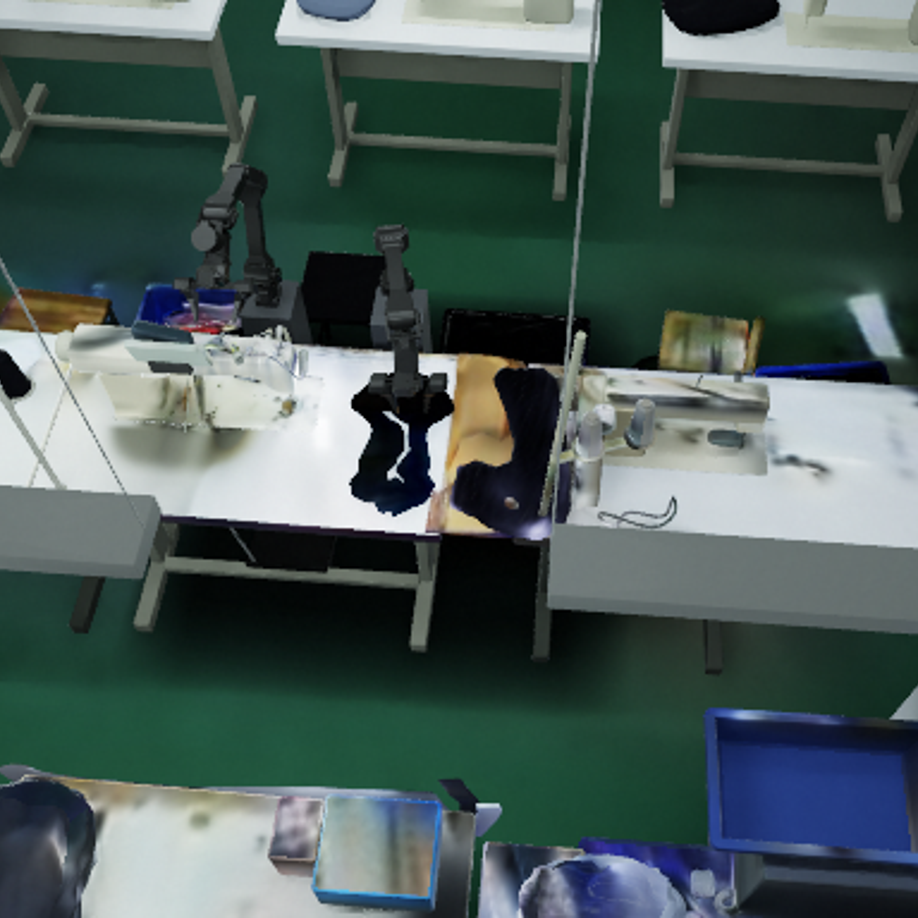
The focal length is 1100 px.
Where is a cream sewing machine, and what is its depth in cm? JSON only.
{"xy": [103, 350], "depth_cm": 264.4}
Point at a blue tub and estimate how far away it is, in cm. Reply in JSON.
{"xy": [761, 754], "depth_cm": 240.8}
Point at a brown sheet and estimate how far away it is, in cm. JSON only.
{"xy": [488, 438], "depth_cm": 279.3}
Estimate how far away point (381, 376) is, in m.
2.62
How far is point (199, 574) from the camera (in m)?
3.40
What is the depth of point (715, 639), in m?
3.25
